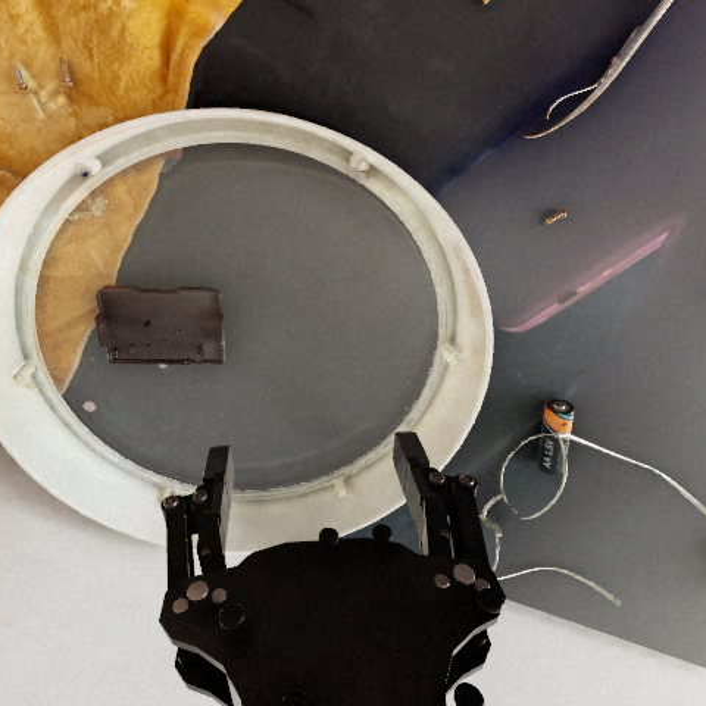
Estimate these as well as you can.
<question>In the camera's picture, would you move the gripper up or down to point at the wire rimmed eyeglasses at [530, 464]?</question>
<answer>Down</answer>
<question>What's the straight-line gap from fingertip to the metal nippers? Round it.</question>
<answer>20 cm</answer>
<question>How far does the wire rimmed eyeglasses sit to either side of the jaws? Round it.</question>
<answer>Right by 13 cm</answer>
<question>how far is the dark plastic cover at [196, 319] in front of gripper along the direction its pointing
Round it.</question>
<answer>5 cm</answer>
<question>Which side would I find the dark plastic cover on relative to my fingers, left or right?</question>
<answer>Left</answer>
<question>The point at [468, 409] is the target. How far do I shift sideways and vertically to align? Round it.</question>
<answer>Right by 8 cm, up by 0 cm</answer>
